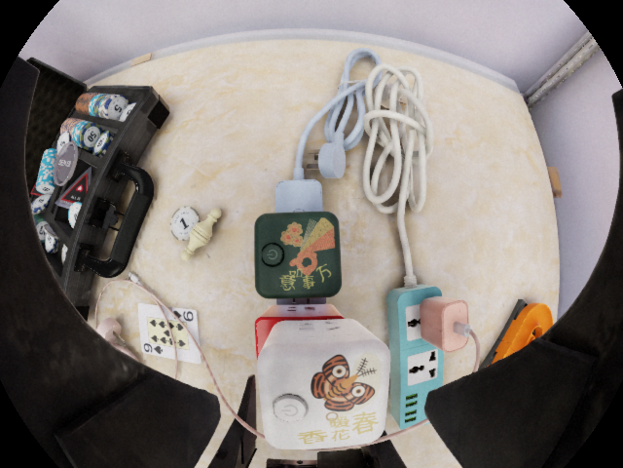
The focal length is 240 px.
**Question:** Say how far the thin pink charging cable located at (136, 279) is from the white cube socket located at (324, 404). [centimeters] Digits only.
**Answer:** 26

**Question:** which one closer to camera, the dark green cube located at (303, 259) or the thin pink charging cable located at (136, 279)?
**Answer:** dark green cube

**Question:** the bundled white cord located at (387, 93) vs pixel (276, 117), which is further away
**Answer:** pixel (276, 117)

**Question:** Out of the white cube socket located at (324, 404) and the small cream figurine located at (202, 237), which one is the farther away?
**Answer:** small cream figurine

**Question:** Check whether the distance from the camera to the coiled blue cable located at (331, 160) is below 39 cm. (Y/N)
**Answer:** Y

**Question:** Which is at less depth: pixel (208, 292) or pixel (267, 321)?
**Answer:** pixel (267, 321)

